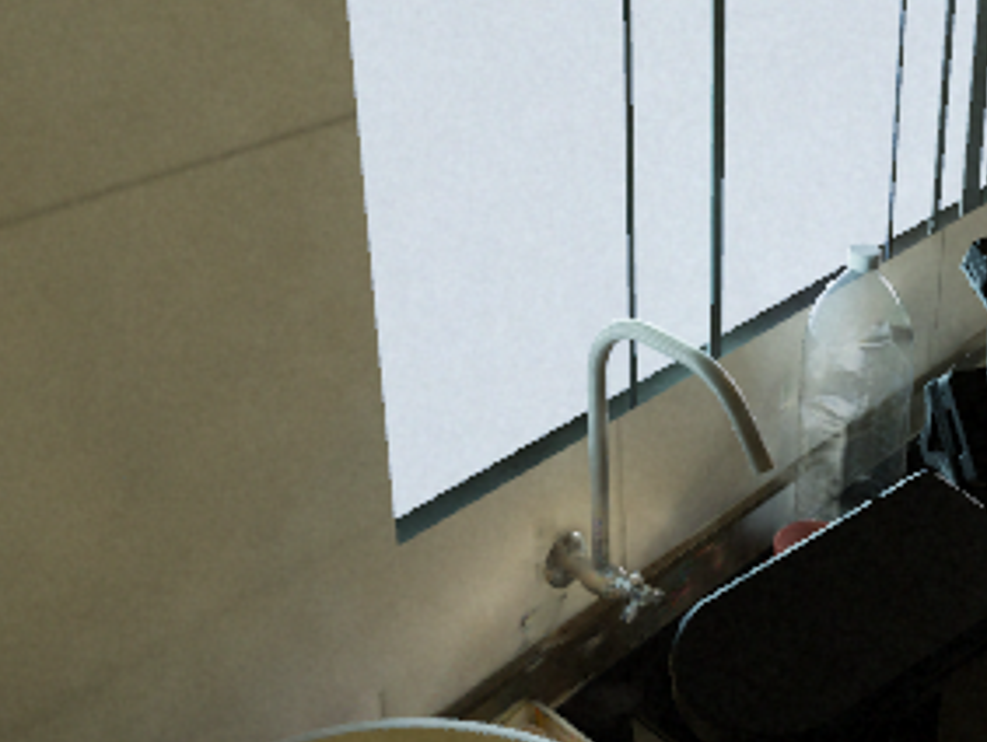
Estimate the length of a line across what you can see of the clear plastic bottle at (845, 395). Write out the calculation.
Real span: about 10.4 cm
Endpoints: (798, 392), (909, 400)
Apparent span = sqrt((909 - 798)^2 + (400 - 392)^2) = 111 px
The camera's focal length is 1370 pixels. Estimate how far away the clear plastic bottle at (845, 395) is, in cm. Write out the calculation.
Depth = focal length * real span / apparent span = 1370 * 10.4 / 111 = 128.4 cm
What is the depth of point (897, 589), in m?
0.564
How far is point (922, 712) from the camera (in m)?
0.559
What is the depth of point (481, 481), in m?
1.126
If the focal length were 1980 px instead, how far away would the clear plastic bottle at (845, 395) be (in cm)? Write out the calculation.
Depth = focal length * real span / apparent span = 1980 * 10.4 / 111 = 185.5 cm
